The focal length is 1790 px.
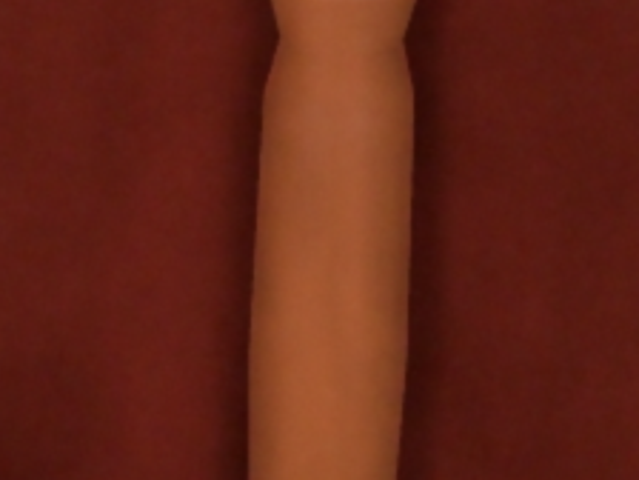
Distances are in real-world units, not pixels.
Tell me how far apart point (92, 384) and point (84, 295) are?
12 mm

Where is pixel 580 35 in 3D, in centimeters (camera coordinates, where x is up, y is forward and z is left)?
(2.1, 19.3, -2.7)

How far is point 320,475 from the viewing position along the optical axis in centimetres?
19.3

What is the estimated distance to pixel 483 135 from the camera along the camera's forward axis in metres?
0.196

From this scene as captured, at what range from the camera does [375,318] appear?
18.6 centimetres

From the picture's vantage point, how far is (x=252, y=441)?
0.649 ft

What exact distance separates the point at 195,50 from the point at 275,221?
2.0cm

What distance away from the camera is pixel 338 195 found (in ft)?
0.588

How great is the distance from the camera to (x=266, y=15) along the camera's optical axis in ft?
0.611

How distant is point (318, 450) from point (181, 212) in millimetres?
30

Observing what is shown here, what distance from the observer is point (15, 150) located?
189 mm

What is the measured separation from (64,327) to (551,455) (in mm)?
61

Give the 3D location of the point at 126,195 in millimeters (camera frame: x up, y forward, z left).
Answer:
(5, 193, 21)

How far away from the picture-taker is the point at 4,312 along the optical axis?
198 mm

